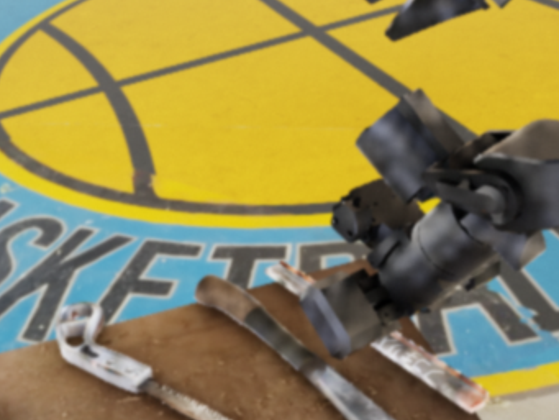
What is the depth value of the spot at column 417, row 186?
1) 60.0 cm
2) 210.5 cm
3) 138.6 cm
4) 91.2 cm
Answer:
1
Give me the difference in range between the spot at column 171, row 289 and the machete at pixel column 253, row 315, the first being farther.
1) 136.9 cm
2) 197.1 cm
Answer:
1
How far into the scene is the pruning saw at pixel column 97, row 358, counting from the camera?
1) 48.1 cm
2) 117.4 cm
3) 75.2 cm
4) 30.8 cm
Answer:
3
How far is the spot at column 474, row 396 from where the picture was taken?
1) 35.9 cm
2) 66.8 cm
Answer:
2
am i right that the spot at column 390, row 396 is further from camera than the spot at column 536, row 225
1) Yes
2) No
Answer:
1
